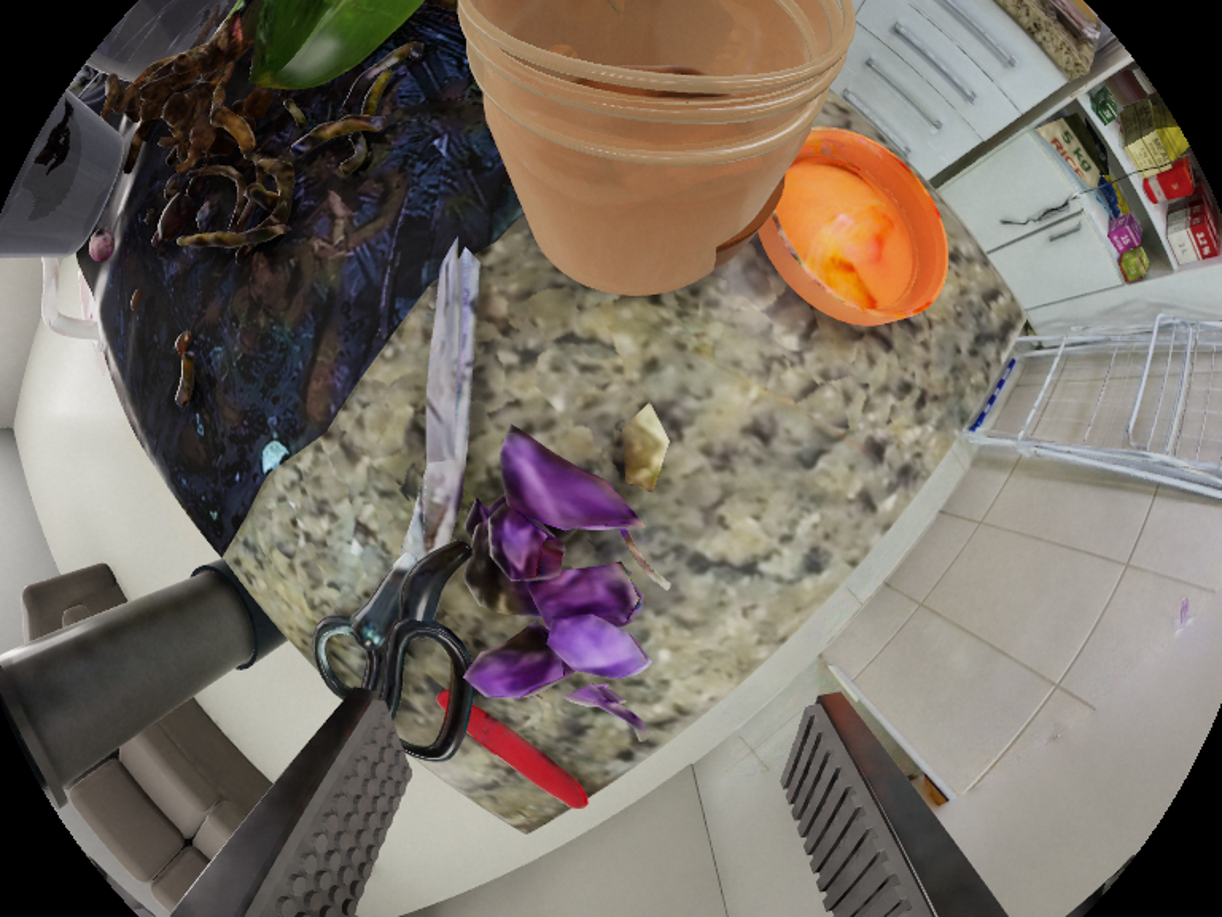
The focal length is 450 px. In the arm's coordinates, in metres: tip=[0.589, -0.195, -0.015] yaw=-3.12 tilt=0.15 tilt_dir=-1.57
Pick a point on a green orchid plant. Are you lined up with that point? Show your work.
Green orchid plant: pixel (325, 50)
Going straight down, the gripper lands at: (600, 630)
Gap right in the picture: about -0.128 m
Gap up in the picture: about 0.234 m
Picture right, in the arm's axes = (cos(yaw), sin(yaw)) = (cos(-3.12), sin(-3.12)) = (-1.000, -0.022)
Picture up, in the arm's axes = (-sin(yaw), cos(yaw)) = (0.022, -1.000)
Move = gap right * picture right + gap up * picture up = -0.128 * (-1.000, -0.022) + 0.234 * (0.022, -1.000) = (0.133, -0.231) m
Target = tip + move = (0.589, -0.195) + (0.133, -0.231) = (0.722, -0.426) m
Length of the move = sqrt(0.133^2 + (-0.231)^2) = 0.267 m
Lined up (within 0.02 m)? 0.267 >= 0.02, so no
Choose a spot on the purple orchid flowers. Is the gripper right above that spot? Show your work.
Purple orchid flowers: pixel (537, 515)
Going straight down, the gripper lands at: (600, 630)
Gap right in the picture: about -0.016 m
Gap up in the picture: about 0.034 m
Picture right, in the arm's axes = (cos(yaw), sin(yaw)) = (cos(-3.12), sin(-3.12)) = (-1.000, -0.022)
Picture up, in the arm's axes = (-sin(yaw), cos(yaw)) = (0.022, -1.000)
Move = gap right * picture right + gap up * picture up = -0.016 * (-1.000, -0.022) + 0.034 * (0.022, -1.000) = (0.017, -0.034) m
Target = tip + move = (0.589, -0.195) + (0.017, -0.034) = (0.606, -0.229) m
Length of the move = sqrt(0.017^2 + (-0.034)^2) = 0.038 m
Lined up (within 0.02 m)? 0.038 >= 0.02, so no
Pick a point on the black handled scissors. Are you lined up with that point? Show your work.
Black handled scissors: pixel (452, 339)
Going straight down, the gripper lands at: (600, 630)
Gap right in the picture: about -0.049 m
Gap up in the picture: about 0.085 m
Picture right, in the arm's axes = (cos(yaw), sin(yaw)) = (cos(-3.12), sin(-3.12)) = (-1.000, -0.022)
Picture up, in the arm's axes = (-sin(yaw), cos(yaw)) = (0.022, -1.000)
Move = gap right * picture right + gap up * picture up = -0.049 * (-1.000, -0.022) + 0.085 * (0.022, -1.000) = (0.051, -0.084) m
Target = tip + move = (0.589, -0.195) + (0.051, -0.084) = (0.640, -0.279) m
Length of the move = sqrt(0.051^2 + (-0.084)^2) = 0.098 m
Lined up (within 0.02 m)? 0.098 >= 0.02, so no
